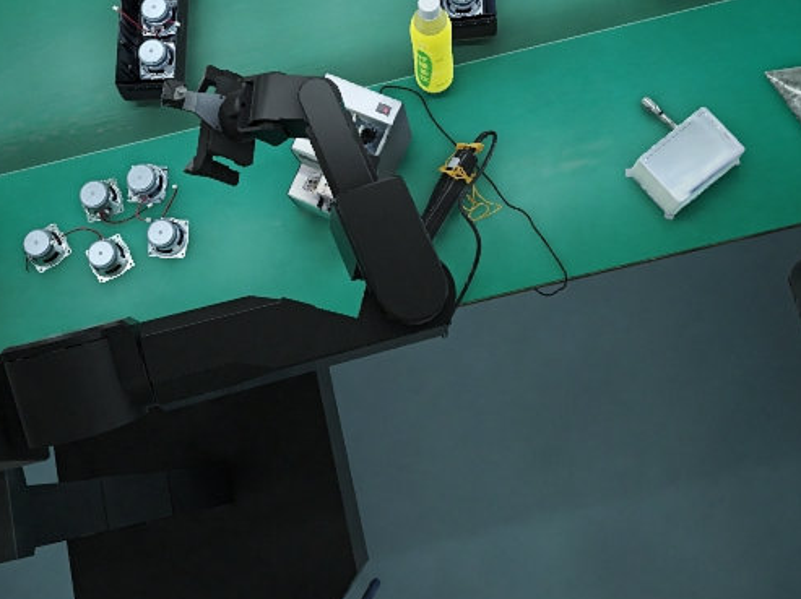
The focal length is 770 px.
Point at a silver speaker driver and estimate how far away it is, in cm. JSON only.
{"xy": [168, 232], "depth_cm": 121.2}
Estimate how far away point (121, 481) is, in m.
1.152
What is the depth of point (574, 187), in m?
1.224
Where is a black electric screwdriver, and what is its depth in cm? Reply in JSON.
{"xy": [442, 208], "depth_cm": 118.6}
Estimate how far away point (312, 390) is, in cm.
169.8
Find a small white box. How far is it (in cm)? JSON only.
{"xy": [662, 176], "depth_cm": 116.5}
